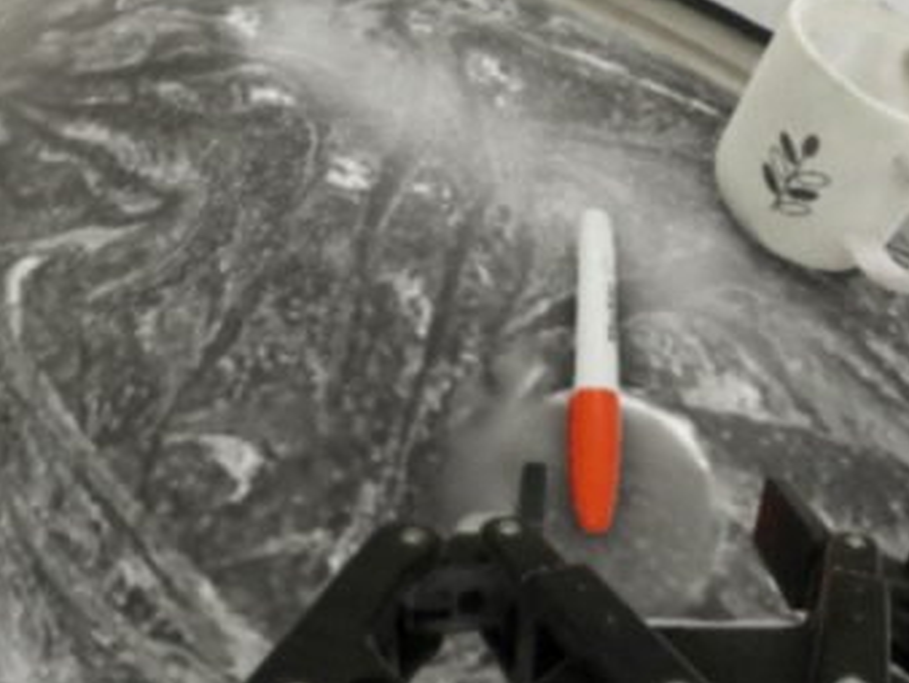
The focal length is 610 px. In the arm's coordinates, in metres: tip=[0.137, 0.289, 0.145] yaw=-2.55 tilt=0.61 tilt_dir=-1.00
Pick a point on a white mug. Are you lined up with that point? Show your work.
White mug: pixel (810, 108)
Spot straight below the gripper: (617, 522)
Offset right in the image ≈ 0.058 m
Offset up in the image ≈ 0.144 m
Image right, in the arm's axes = (cos(yaw), sin(yaw)) = (cos(-2.55), sin(-2.55)) = (-0.830, -0.558)
Image up, in the arm's axes = (-sin(yaw), cos(yaw)) = (0.558, -0.830)
Move = offset right × image right + offset up × image up = 0.058 × (-0.830, -0.558) + 0.144 × (0.558, -0.830) = (0.032, -0.152) m
Target = tip + move = (0.137, 0.289) + (0.032, -0.152) = (0.169, 0.137) m
Length of the move = √(0.032² + (-0.152)²) = 0.155 m
Lined up (within 0.02 m)? 0.155 ≥ 0.02, so no
